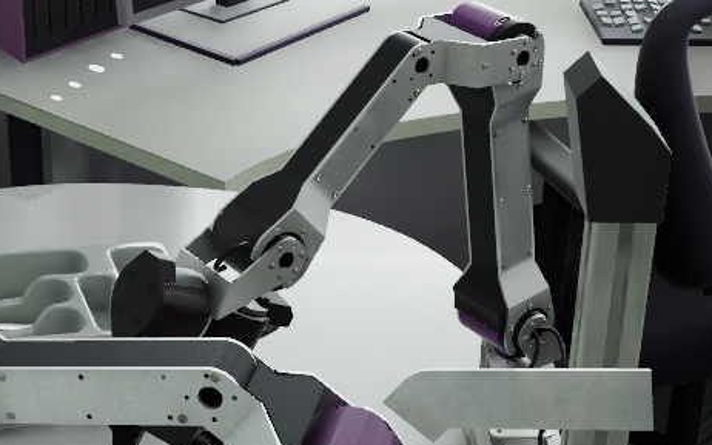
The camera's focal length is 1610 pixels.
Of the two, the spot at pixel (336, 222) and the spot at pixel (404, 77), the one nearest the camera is the spot at pixel (404, 77).
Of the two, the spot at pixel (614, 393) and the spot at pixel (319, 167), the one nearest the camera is the spot at pixel (614, 393).
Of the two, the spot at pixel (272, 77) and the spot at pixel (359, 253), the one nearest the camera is the spot at pixel (359, 253).
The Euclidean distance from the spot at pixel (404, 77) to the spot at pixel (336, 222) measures 2.4 feet.
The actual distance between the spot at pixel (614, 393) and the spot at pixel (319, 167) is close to 1.5 feet.
